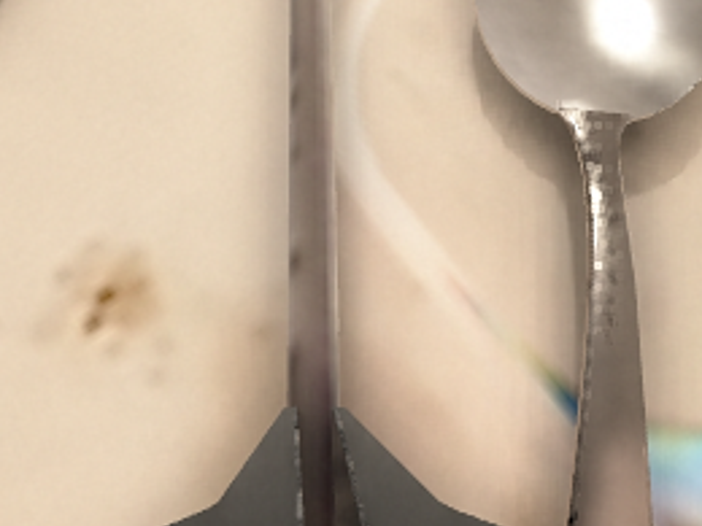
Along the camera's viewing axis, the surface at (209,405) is 9 cm out.
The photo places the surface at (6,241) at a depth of 9 cm.
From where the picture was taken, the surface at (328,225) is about 9 cm away.
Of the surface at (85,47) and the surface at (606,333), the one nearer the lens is the surface at (606,333).
